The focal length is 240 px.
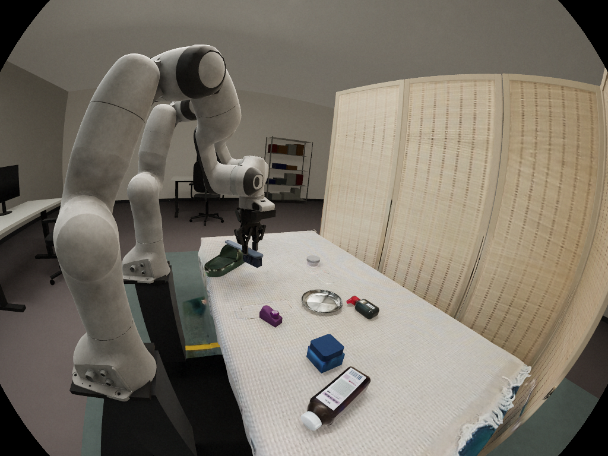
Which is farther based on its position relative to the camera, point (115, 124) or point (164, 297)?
point (164, 297)

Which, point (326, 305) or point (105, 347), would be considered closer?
point (105, 347)

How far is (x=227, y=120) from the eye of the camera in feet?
1.573

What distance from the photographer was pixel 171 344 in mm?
834

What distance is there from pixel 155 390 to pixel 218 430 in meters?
0.598

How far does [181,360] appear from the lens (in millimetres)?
875

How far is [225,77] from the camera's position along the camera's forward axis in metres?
0.417

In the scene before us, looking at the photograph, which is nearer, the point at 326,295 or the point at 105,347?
the point at 105,347

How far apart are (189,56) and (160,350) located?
3.573 feet

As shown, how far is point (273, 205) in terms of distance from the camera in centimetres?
77.6

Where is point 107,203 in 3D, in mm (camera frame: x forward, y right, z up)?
(305, -337, 42)

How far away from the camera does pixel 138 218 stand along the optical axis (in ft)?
2.188

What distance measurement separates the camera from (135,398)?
0.296 meters

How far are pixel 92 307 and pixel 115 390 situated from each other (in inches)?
8.23

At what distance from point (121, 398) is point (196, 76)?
1.999ft

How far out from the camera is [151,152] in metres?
0.634

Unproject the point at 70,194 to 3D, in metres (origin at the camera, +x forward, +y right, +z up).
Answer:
(0.245, -0.377, 0.054)
